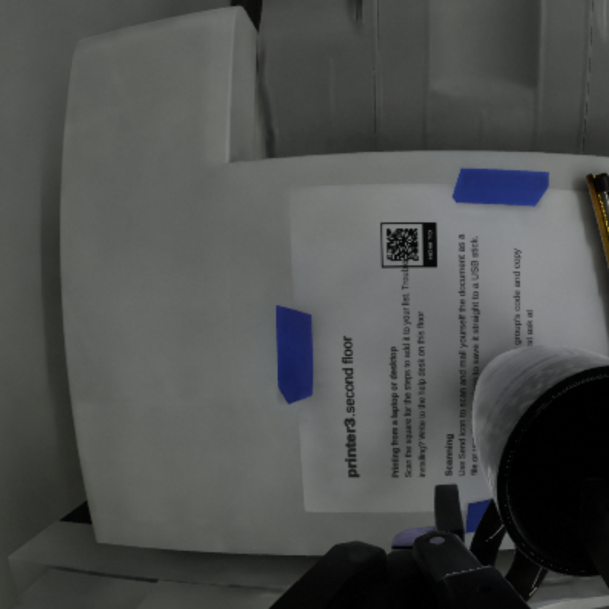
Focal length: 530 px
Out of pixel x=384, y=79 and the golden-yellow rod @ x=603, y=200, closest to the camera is the golden-yellow rod @ x=603, y=200.
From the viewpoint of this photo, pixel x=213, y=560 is thirty-eight centimetres away.
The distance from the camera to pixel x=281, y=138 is forty-three centimetres.
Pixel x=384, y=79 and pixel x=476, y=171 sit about thirteen centimetres from each other.
